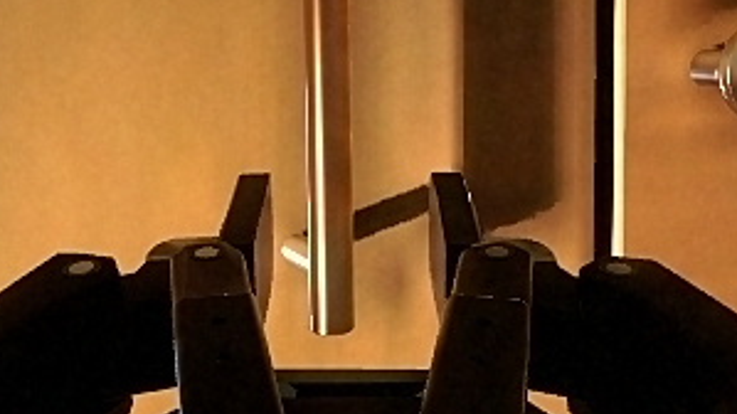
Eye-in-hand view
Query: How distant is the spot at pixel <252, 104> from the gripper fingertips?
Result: 6.8 centimeters.
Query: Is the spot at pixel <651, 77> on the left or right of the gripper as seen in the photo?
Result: Right.
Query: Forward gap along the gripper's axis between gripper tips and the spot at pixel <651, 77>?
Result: 11.5 centimeters.
